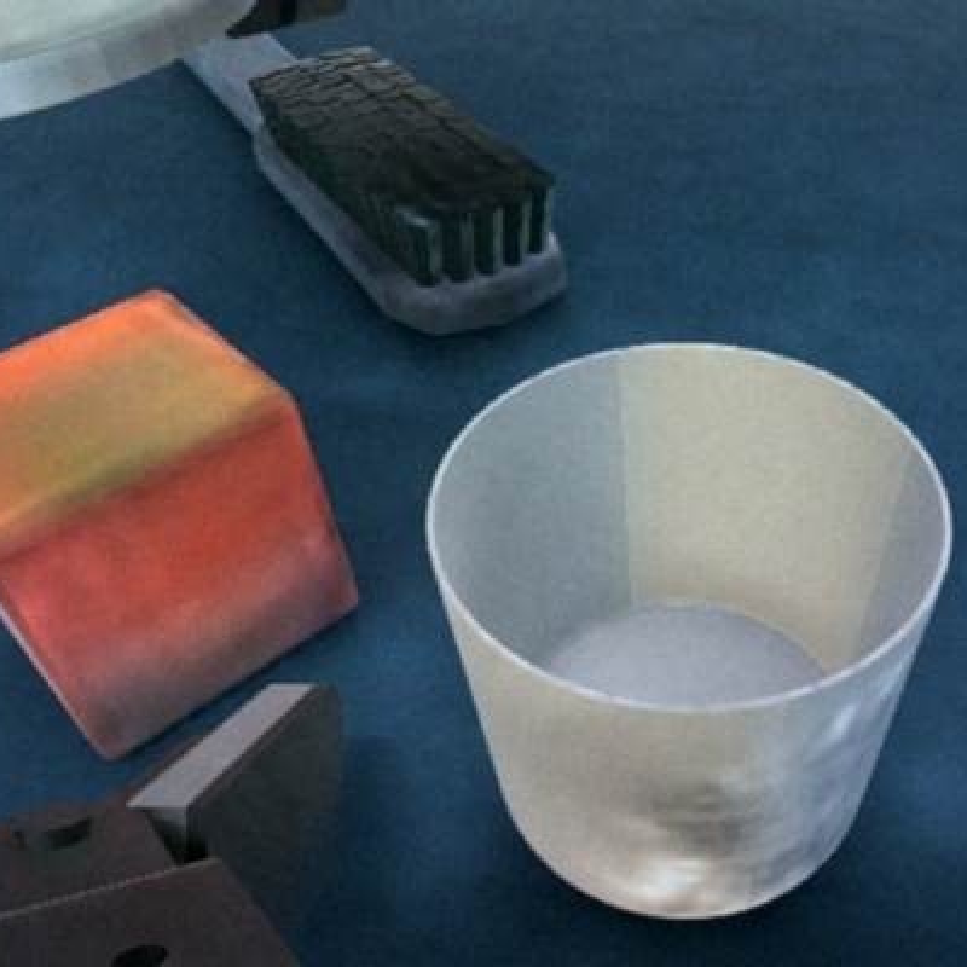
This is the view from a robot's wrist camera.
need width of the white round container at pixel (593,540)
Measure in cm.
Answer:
5.0 cm
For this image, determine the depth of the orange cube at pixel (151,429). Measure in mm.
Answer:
123 mm
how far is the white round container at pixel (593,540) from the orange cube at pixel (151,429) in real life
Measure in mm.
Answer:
57 mm
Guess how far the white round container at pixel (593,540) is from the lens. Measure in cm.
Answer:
14.1 cm
